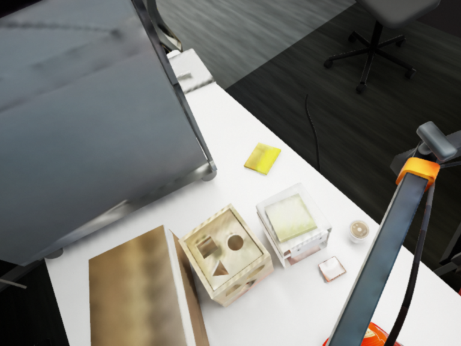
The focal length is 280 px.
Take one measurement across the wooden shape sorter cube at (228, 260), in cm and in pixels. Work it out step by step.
True size ~ 19.2 cm
Opposite edges: (201, 223), (250, 289)
Size in pixels = sqrt((250 - 201)**2 + (289 - 223)**2) = 82 px
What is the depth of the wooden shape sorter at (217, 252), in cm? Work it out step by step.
True size ~ 11.7 cm
Opposite edges: (199, 266), (246, 232)
Size in pixels = sqrt((246 - 199)**2 + (266 - 232)**2) = 58 px
Depth = focal length * true size / size in pixels = 280 * 11.7 / 58 = 56.5 cm
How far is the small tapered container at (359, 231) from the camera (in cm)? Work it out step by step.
True size ~ 5.6 cm
Opposite edges: (359, 219), (359, 243)
Size in pixels = 243 - 219 = 24 px
Depth = focal length * true size / size in pixels = 280 * 5.6 / 24 = 65.3 cm
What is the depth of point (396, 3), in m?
1.372
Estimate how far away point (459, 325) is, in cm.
55.3
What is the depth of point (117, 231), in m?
0.810
